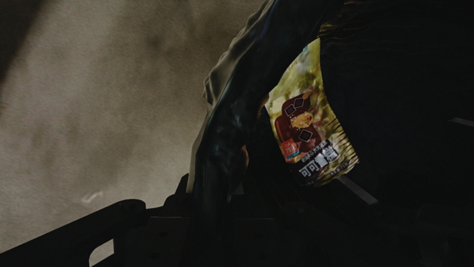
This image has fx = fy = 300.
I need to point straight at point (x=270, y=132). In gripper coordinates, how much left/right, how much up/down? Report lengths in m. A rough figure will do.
right: 0.06; down: 0.03

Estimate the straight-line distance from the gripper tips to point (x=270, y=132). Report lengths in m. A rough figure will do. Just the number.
0.24

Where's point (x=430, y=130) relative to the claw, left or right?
right

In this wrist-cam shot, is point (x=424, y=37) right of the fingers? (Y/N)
Y.

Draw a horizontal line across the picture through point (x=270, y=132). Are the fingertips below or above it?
Below.

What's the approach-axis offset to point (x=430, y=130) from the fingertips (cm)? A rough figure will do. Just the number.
14

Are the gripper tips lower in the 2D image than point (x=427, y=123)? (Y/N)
Y.

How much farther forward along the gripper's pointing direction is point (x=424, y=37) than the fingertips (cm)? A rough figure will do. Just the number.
9

